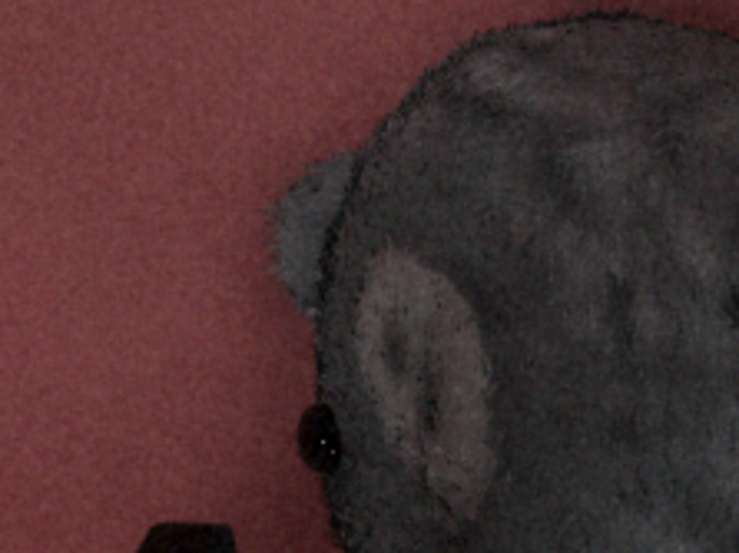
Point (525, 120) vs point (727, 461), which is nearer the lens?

point (727, 461)

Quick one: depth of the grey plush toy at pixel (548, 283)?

about 0.130 m

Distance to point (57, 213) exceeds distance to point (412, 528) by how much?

about 0.059 m

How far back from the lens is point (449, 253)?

about 0.144 m

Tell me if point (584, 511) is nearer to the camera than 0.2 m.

yep

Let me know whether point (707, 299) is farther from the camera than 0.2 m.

nope

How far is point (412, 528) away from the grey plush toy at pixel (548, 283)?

about 0.038 m

